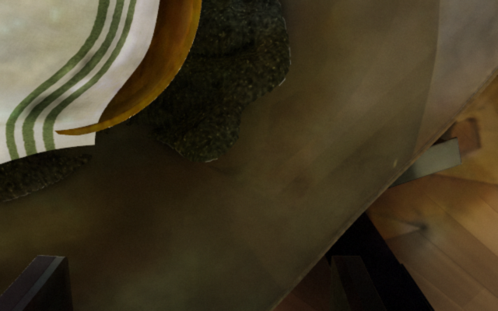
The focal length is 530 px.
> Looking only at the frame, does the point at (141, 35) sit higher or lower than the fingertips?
Higher
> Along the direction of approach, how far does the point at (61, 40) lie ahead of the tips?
38.4 cm
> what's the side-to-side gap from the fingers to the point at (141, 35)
Left: 9.4 cm
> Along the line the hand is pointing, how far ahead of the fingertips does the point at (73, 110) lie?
36.5 cm
